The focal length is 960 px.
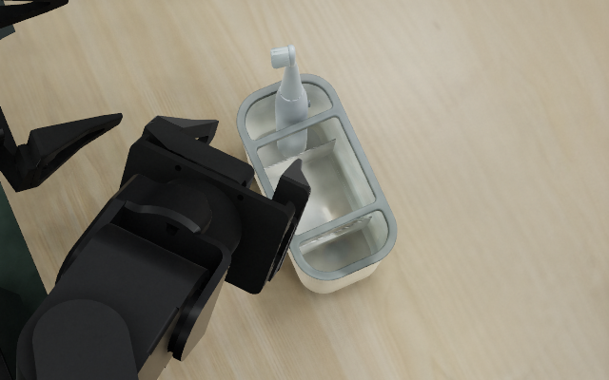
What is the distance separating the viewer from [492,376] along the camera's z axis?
0.773m

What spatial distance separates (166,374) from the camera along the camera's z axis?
2.527 ft

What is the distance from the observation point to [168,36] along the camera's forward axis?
2.727 feet

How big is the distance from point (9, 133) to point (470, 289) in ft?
1.249

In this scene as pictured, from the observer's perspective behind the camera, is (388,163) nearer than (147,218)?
No

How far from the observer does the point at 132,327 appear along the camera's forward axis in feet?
1.491

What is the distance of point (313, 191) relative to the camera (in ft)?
2.629

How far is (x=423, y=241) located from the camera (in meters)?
0.795

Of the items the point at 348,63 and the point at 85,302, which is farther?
the point at 348,63

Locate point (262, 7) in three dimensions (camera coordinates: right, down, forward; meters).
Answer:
(-0.037, -0.160, 0.838)

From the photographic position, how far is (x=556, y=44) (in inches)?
32.81

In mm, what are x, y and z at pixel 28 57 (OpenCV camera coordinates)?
(-238, -114, 826)

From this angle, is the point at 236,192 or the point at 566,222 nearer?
the point at 236,192

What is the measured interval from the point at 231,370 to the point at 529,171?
0.298 metres

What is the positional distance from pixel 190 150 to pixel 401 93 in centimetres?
30.1

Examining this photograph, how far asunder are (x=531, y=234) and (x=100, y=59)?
394mm

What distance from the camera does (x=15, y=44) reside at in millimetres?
828
